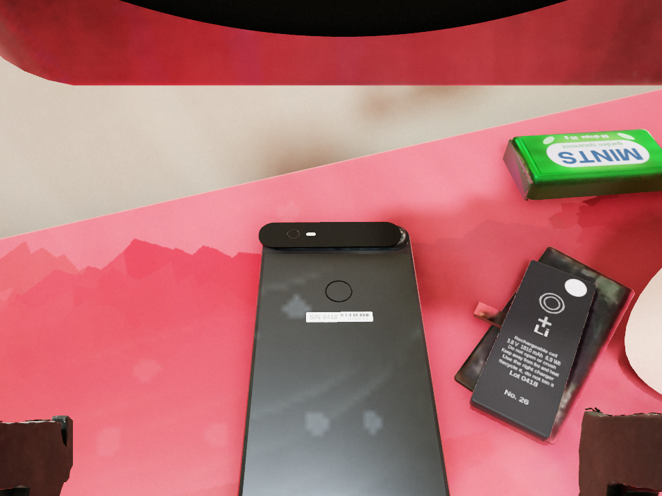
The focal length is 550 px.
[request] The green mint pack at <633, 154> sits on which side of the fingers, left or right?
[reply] Going by the photo, right.
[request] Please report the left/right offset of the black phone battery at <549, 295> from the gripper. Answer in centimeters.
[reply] 10.1 cm to the right to line up with the black phone battery at <549, 295>.
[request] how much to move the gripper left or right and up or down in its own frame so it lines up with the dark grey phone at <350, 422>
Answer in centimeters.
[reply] In gripper coordinates, pointing the fingers straight at the dark grey phone at <350, 422> calls for a shift of 0.6 cm to the right and 4.5 cm down.
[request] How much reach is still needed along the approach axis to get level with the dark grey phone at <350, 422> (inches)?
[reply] About 4.4 in along the axis.
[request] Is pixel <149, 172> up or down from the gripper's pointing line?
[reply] In gripper coordinates, pointing straight at pixel <149, 172> requires the gripper to move up.
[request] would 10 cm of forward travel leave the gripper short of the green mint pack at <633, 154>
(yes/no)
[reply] Yes
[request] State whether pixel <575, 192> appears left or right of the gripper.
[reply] Pretty sure it's right.
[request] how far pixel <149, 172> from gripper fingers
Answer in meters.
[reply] That's about 0.252 m.
